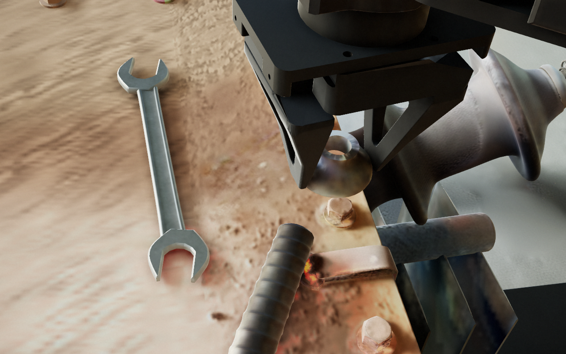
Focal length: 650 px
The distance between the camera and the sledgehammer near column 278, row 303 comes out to 34.5 cm.
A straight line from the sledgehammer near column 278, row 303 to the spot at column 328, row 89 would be 13.0 cm long.
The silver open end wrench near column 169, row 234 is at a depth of 39.5 cm.
